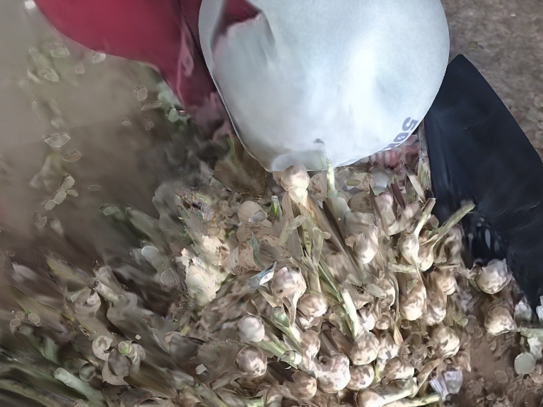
Operator: the depth at the white garlic bulb seen at [375, 397]?
a. 4.9 feet b. 8.3 feet
Robot: a
Operator: So how much further back is point [71, 174] than point [215, 401], then?
a. 4.2 feet b. 9.1 feet c. 0.9 feet d. 2.0 feet
Robot: c
Operator: What's the distance to point [45, 391] from the camera position?
a. 19.0 feet b. 2.6 feet c. 9.7 feet d. 5.0 feet
Robot: d
Operator: Quick check: how far is the white garlic bulb seen at [375, 397] from point [36, 152]?
a. 2.3 feet b. 1.2 feet
Robot: a
Operator: Camera distance of point [49, 236]?
a. 1.2 feet b. 5.4 feet c. 3.3 feet d. 2.0 feet
Robot: b
Operator: Depth reading at point [225, 237]?
a. 1.3 feet b. 5.4 feet c. 2.6 feet
Robot: b
Operator: Determine the distance from point [215, 401] to point [27, 195].
a. 0.6 feet b. 1.7 feet c. 1.0 feet
Robot: b
